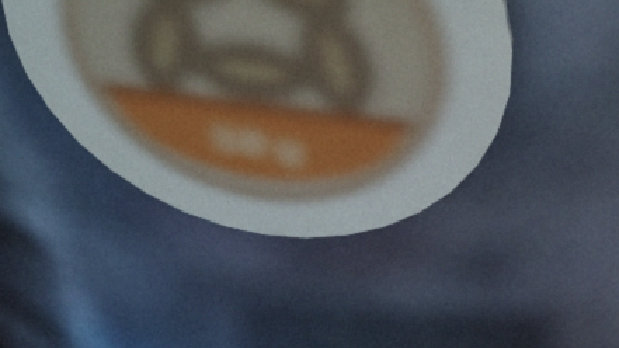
Question: Could you tell me how far apart the point at (343, 192) and the point at (316, 169) really are in cm?
Answer: 0.3 cm

Question: I'd like to know the distance between the point at (334, 320) and the point at (315, 164). In cm, please.
Answer: 2.0 cm

Question: How far is the point at (62, 271) from me, looking through this camera in cm?
Answer: 8.0 cm

Question: Is the gap between the camera and the point at (315, 164) smaller than 10 cm?
Answer: Yes

Question: Give me the direct distance from the point at (294, 204) to the point at (591, 293). In cm, please.
Answer: 2.6 cm

